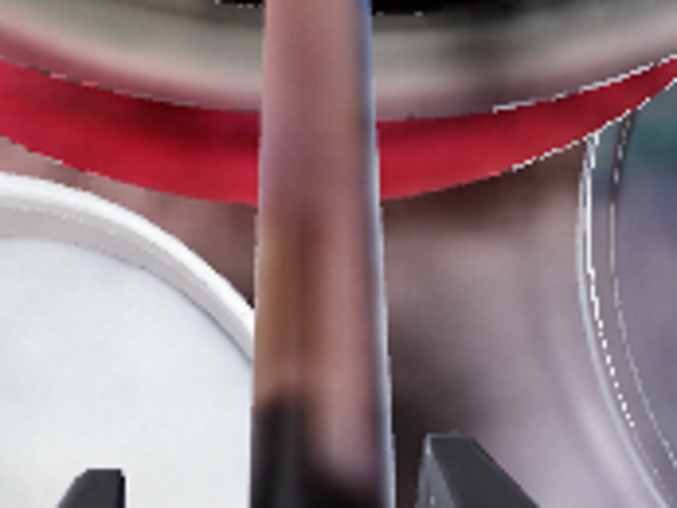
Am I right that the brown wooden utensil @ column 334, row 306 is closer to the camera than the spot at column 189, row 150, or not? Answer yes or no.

Yes.

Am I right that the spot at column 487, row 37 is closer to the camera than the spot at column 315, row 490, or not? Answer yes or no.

No.

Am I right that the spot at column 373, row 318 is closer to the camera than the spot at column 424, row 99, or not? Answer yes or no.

Yes.

